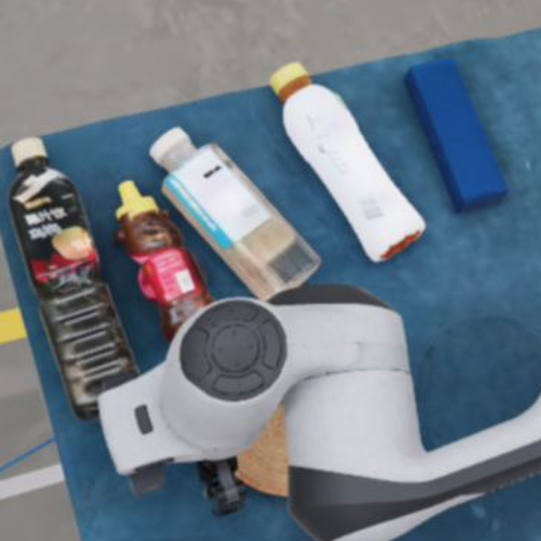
- Estimate the distance between the camera and point <314, 141>.
- 119.9 centimetres
- Give me the direct distance from the dark blue box seen at <437, 111> to the clear bottle seen at <234, 212>.
- 25.6 centimetres
- what is distance of the white bottle seen at <347, 166> to the camera
- 119.1 centimetres
- does the camera sit more than 200 centimetres from the brown sauce bottle seen at <143, 239>
Reply YES or NO.
- NO
- Depth ordering question: the large dark bottle seen at <60, 255> in front of point <363, 378> relative to the camera? Reply YES or NO.
- NO
- Depth to the dark blue box seen at <437, 111>, please.
- 125.4 centimetres
